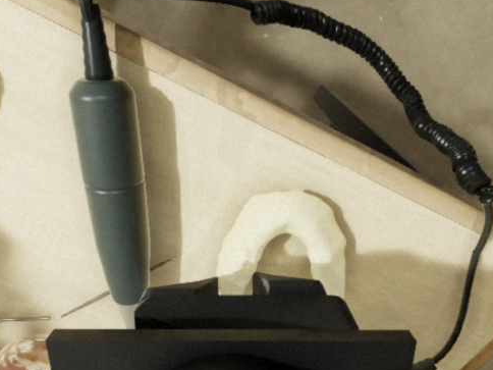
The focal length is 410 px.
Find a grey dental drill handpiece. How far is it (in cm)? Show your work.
Location: (104, 137)
Edge pixels: (81, 172), (142, 161)
Span in the image = sqrt((142 - 81)^2 + (172 - 161)^2) = 62 px
Physical span: about 2.6 cm
Distance = focal length * physical span / span in the image = 410 * 2.6 / 62 = 17.2 cm
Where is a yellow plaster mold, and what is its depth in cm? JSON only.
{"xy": [239, 256], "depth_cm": 20.0}
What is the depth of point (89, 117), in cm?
16.0
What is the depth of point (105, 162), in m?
0.169
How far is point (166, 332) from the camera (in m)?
0.116
